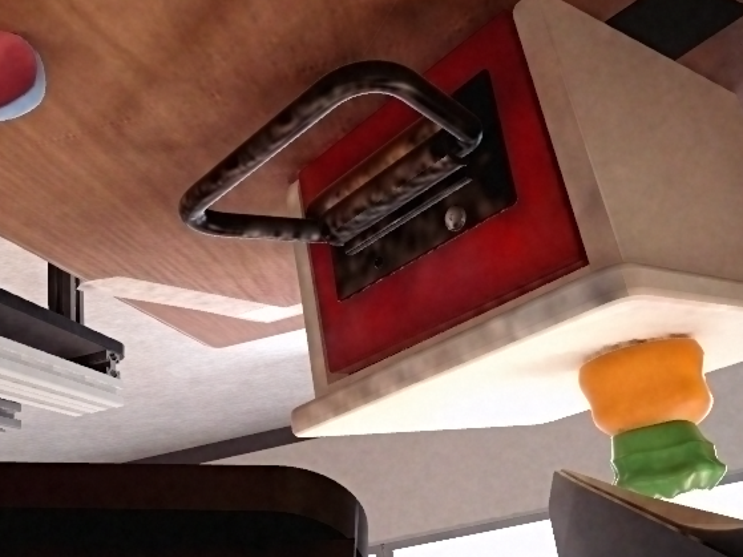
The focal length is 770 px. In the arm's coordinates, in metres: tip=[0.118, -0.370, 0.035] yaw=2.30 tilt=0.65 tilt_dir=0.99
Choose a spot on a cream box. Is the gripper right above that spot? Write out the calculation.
Cream box: pixel (613, 107)
Going straight down, the gripper lands at: (313, 91)
Offset right in the image: about 0.086 m
Offset up in the image: about -0.027 m
Image right, in the arm's axes = (cos(yaw), sin(yaw)) = (cos(2.30), sin(2.30)) = (-0.666, 0.746)
Image up, in the arm's axes = (-sin(yaw), cos(yaw)) = (-0.746, -0.666)
Move = offset right * image right + offset up * image up = 0.086 * (-0.666, 0.746) + (-0.027) * (-0.746, -0.666) = (-0.037, 0.082) m
New position = tip + move = (0.118, -0.370) + (-0.037, 0.082) = (0.081, -0.288) m
Length of the move = sqrt((-0.037)^2 + 0.082^2) = 0.090 m
Lined up (within 0.02 m)? 0.090 >= 0.02, so no
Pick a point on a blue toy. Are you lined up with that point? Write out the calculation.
Blue toy: pixel (12, 89)
Going straight down, the gripper lands at: (313, 91)
Offset right in the image: about -0.081 m
Offset up in the image: about -0.012 m
Image right, in the arm's axes = (cos(yaw), sin(yaw)) = (cos(2.30), sin(2.30)) = (-0.666, 0.746)
Image up, in the arm's axes = (-sin(yaw), cos(yaw)) = (-0.746, -0.666)
Move = offset right * image right + offset up * image up = -0.081 * (-0.666, 0.746) + (-0.012) * (-0.746, -0.666) = (0.063, -0.052) m
New position = tip + move = (0.118, -0.370) + (0.063, -0.052) = (0.181, -0.422) m
Length of the move = sqrt(0.063^2 + (-0.052)^2) = 0.082 m
Lined up (within 0.02 m)? 0.082 >= 0.02, so no
